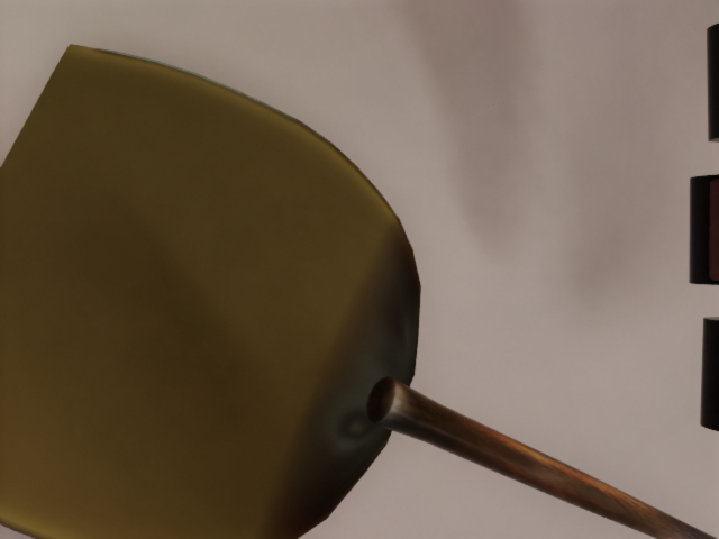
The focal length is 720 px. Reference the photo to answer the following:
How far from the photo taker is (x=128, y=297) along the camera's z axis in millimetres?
169

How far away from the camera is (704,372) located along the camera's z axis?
6.74 inches

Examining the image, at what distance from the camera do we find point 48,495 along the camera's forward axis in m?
0.157

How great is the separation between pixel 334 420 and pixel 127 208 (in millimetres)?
71

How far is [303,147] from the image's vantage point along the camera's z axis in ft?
0.571

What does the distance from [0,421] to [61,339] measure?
0.072 ft

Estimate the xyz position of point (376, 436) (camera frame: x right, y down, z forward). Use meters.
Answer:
(0.004, 0.037, 0.161)

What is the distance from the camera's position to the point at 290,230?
17.2cm

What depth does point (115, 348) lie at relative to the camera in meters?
0.167

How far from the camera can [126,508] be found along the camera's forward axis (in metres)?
0.157

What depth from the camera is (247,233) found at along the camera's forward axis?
0.172m

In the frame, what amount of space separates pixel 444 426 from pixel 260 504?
4.5 centimetres

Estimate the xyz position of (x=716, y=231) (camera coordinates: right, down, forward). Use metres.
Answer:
(0.082, -0.009, 0.166)

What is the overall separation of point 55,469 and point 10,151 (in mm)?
77

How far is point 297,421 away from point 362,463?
1.8 centimetres

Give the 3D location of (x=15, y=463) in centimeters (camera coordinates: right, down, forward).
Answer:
(-7.6, 4.3, 15.9)

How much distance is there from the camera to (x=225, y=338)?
16.8 cm

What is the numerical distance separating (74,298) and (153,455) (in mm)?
41
